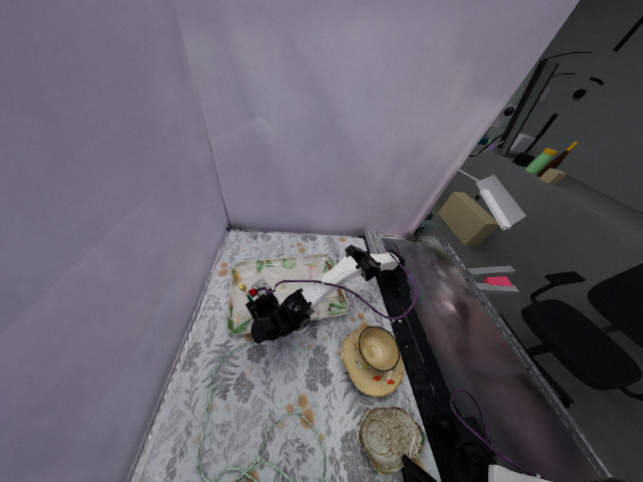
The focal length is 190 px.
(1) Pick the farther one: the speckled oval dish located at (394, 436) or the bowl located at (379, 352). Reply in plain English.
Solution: That's the bowl.
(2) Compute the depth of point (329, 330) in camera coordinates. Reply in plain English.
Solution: Maybe 27.3 inches.
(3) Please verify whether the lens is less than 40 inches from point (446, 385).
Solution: Yes.
